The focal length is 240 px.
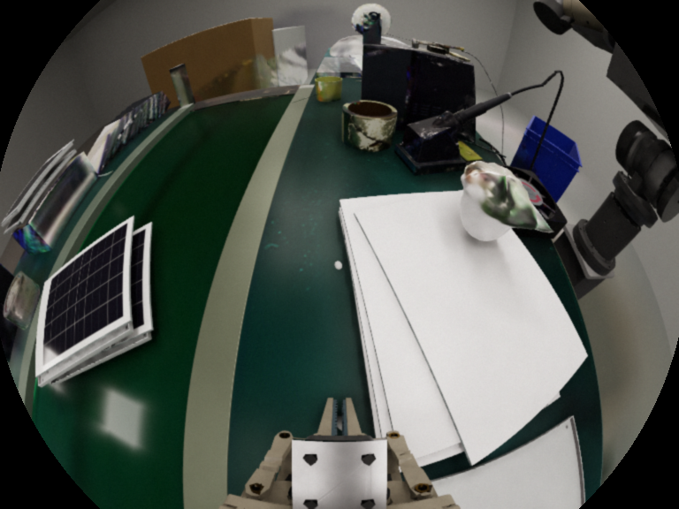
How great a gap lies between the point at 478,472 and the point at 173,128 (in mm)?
955

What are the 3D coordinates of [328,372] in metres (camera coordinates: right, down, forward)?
(-0.009, 0.098, 0.183)

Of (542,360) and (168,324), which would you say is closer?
(542,360)

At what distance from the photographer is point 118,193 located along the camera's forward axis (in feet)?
1.23

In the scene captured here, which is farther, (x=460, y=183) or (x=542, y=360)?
(x=460, y=183)

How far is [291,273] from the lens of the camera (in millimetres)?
239

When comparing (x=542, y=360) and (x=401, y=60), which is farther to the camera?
(x=401, y=60)

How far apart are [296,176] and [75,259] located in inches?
15.56

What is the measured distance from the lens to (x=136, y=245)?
258 mm

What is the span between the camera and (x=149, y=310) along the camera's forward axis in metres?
0.20

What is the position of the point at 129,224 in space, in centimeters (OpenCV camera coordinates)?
(-30.2, -4.4, 25.2)

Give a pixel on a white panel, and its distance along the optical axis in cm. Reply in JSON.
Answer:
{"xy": [464, 312], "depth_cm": 18.2}

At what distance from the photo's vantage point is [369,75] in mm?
335

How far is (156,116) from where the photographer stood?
1.928ft

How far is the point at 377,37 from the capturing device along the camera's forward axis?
283 mm

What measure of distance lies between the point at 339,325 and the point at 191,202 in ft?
1.02

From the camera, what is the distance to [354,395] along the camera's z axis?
172mm

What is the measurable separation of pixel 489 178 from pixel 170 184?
1.641 feet

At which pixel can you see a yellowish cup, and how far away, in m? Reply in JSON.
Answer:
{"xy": [324, 88], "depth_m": 0.487}

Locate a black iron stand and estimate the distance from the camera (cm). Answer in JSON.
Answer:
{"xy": [421, 147], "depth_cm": 31.1}
